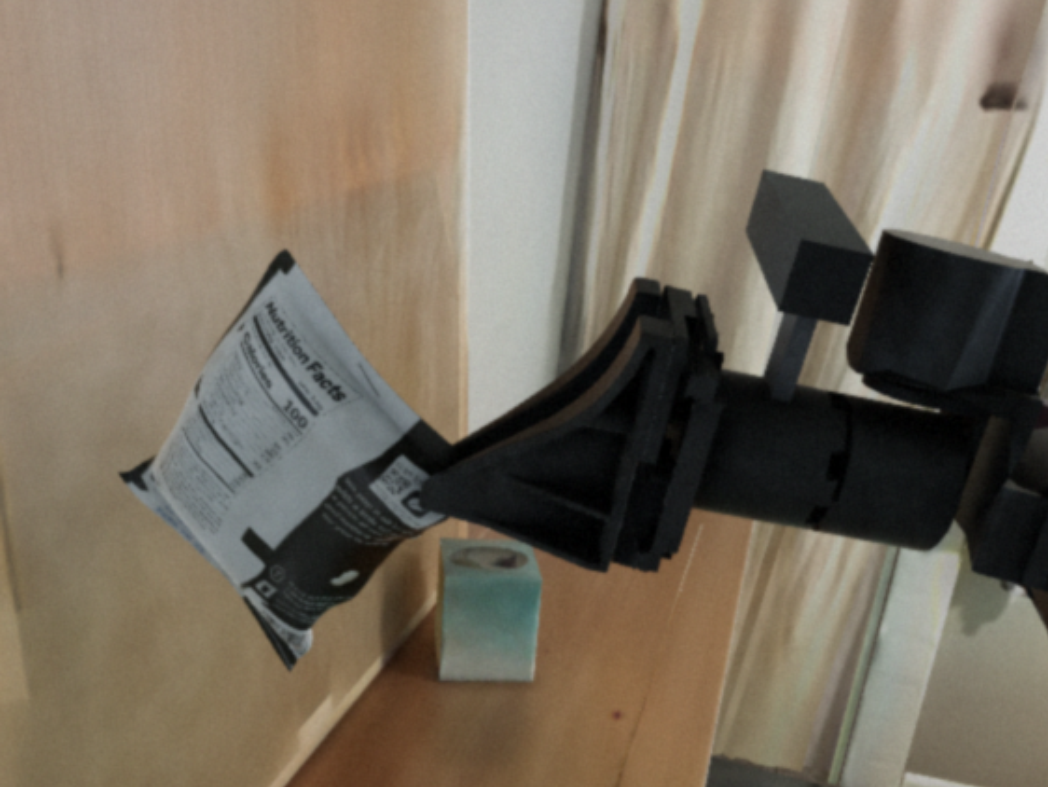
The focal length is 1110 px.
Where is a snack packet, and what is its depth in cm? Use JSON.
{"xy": [276, 521], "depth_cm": 47.1}
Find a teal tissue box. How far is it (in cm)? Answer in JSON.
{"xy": [478, 620], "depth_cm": 124.6}
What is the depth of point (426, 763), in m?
1.113
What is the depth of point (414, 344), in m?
1.264
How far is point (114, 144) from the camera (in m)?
0.698
